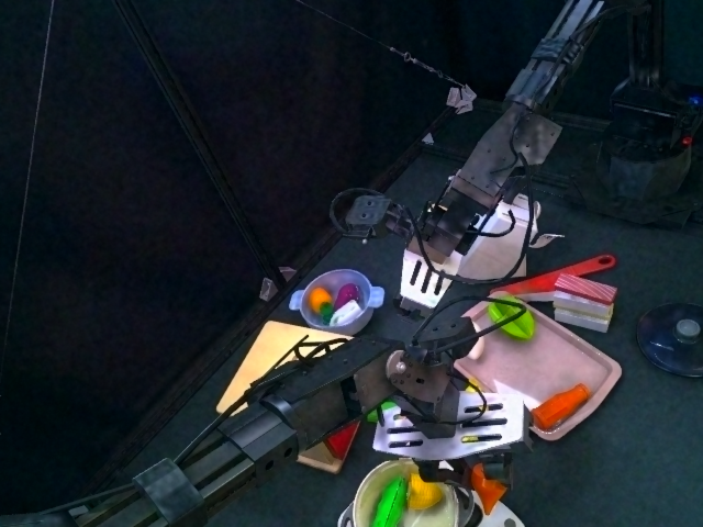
(1) The spot at pixel (320, 122) vs the striped toy food block at (603, 292): is the first one farther from the camera?
Solution: Yes.
(2) the camera and the spot at pixel (302, 130) less than 41 cm apart?
Solution: No.
(3) How far off is the striped toy food block at (603, 292) from the spot at pixel (302, 130)? No need to be exact.
Solution: 52 cm.
